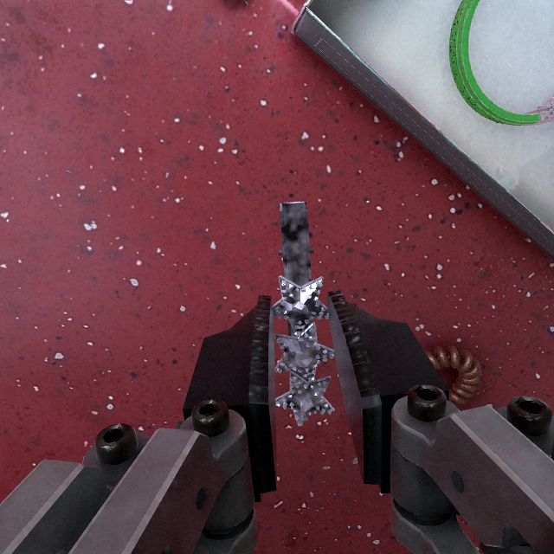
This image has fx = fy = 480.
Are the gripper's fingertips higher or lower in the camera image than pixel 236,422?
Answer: higher
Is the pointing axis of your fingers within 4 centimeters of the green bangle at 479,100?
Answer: no
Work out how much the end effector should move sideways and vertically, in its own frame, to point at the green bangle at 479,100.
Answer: right by 9.0 centimeters, up by 5.8 centimeters
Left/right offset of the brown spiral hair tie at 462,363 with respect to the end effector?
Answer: right by 9.7 centimeters
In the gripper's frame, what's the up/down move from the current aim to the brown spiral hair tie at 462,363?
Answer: down by 7.8 centimeters
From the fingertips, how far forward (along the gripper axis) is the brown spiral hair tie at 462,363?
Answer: around 10.6 centimeters
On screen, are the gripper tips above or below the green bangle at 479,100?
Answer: below
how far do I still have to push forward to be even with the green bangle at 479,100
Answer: around 11.3 centimeters
